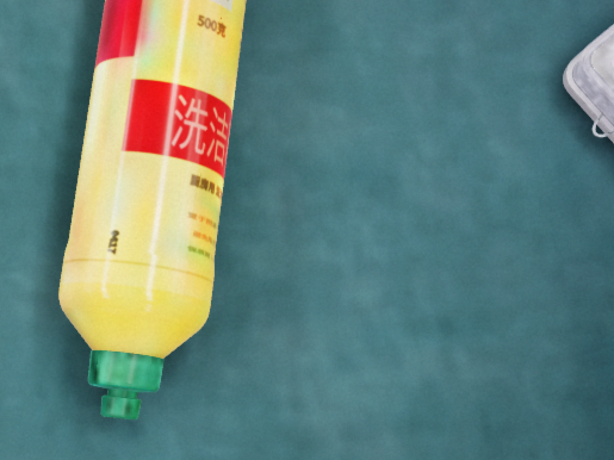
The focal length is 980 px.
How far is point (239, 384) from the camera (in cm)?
41.9
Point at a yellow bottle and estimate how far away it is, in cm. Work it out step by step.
Position in the image: (156, 273)
Opposite edges: (82, 150), (225, 167)
Apparent size = sqrt((225 - 82)^2 + (167 - 150)^2) = 144 px
Real size ≈ 5.7 cm
Depth = focal length * real size / apparent size = 980 * 5.7 / 144 = 38.8 cm
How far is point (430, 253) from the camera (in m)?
0.434
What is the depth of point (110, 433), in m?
0.412
